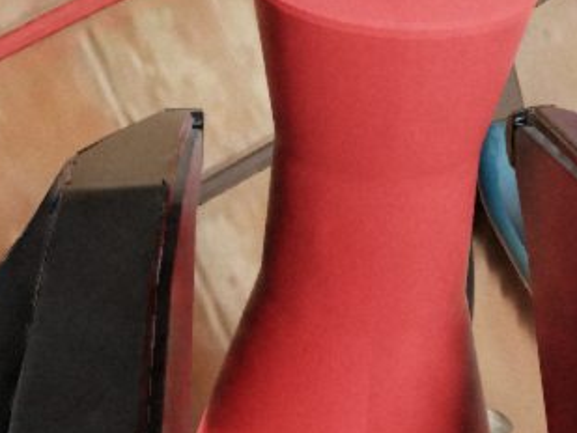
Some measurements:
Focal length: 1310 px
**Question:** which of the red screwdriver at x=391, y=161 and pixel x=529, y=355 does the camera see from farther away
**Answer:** I think pixel x=529, y=355.

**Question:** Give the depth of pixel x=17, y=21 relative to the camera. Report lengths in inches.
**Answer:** The camera is 8.9 inches from pixel x=17, y=21.

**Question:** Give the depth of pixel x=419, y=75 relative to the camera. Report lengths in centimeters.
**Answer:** It's roughly 8.3 centimeters from the lens.

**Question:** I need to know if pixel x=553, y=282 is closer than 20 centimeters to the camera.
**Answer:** Yes

